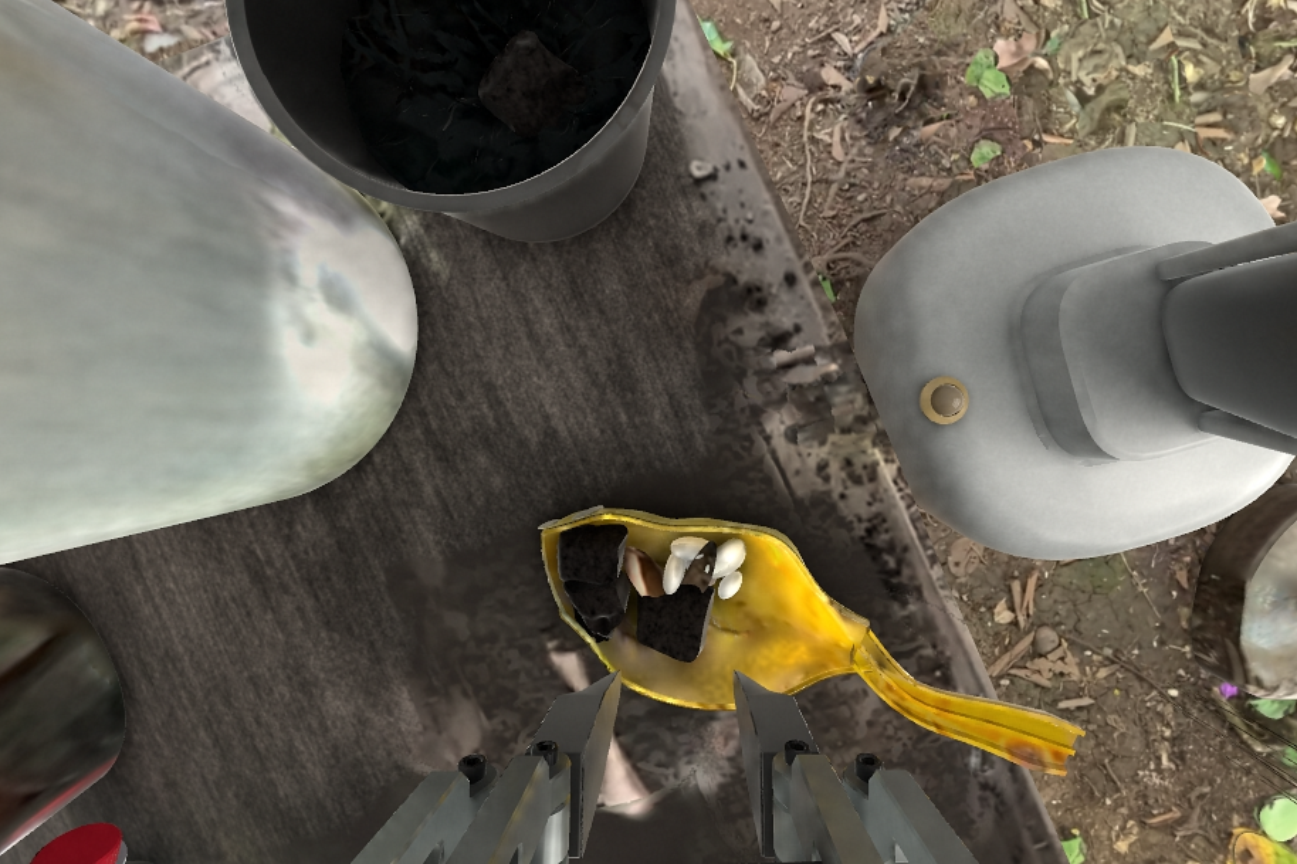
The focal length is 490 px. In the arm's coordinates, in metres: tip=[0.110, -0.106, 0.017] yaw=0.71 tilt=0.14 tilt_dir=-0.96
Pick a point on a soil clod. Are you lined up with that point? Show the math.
Soil clod: pixel (674, 619)
Going straight down, the gripper lands at: (681, 591)
Error right in the picture ~ -0.003 m
Error up in the picture ~ -0.009 m
Picture right, in the arm's axes = (cos(yaw), sin(yaw)) = (cos(0.71), sin(0.71)) = (0.758, 0.652)
Picture up, in the arm's axes = (-sin(yaw), cos(yaw)) = (-0.652, 0.758)
Move = error right * picture right + error up * picture up = -0.003 * (0.758, 0.652) + (-0.009) * (-0.652, 0.758) = (0.004, -0.009) m
Target = tip + move = (0.110, -0.106) + (0.004, -0.009) = (0.114, -0.115) m
Length of the move = sqrt(0.004**2 + (-0.009)**2) = 0.010 m
Lined up (within 0.02 m)? 0.010 < 0.02, so yes
